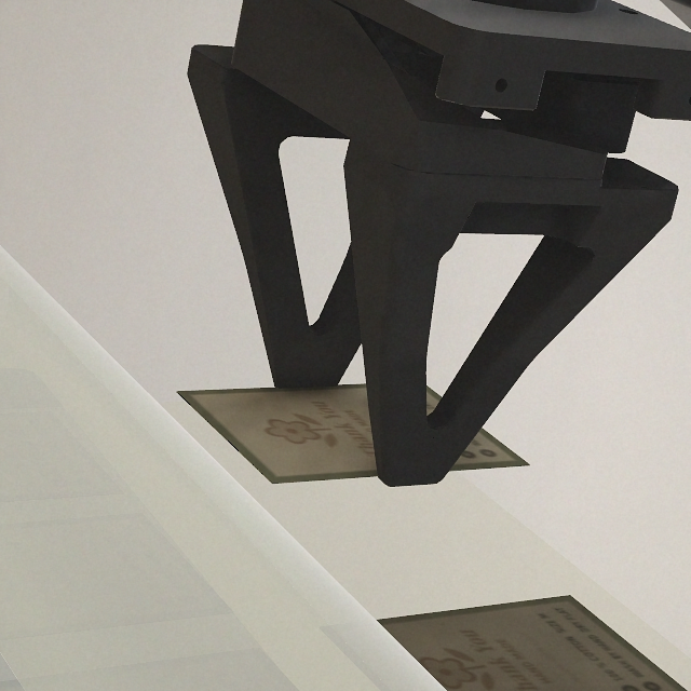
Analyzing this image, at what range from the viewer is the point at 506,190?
1.130 feet

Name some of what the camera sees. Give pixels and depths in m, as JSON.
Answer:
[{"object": "beige card", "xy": [339, 415], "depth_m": 0.413}]

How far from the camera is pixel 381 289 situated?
35.3 cm

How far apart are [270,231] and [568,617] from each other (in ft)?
0.339

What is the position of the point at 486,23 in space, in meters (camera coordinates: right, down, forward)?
(0.024, -0.056, 0.328)

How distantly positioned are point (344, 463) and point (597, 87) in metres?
0.092

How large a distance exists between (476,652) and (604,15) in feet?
0.418

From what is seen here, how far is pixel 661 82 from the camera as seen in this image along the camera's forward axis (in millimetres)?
345

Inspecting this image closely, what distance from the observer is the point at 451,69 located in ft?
1.060

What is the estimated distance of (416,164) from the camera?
33.3 centimetres

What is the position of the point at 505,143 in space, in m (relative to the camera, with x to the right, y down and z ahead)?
(0.029, -0.037, 0.341)

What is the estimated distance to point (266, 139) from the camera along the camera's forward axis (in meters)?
0.396

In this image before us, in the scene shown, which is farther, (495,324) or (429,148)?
(495,324)

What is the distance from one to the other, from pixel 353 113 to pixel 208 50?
0.207ft

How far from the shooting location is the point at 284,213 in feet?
1.327

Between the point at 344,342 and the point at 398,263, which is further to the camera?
the point at 344,342

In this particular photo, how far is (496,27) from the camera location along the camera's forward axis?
1.070 feet

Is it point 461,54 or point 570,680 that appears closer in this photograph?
point 461,54
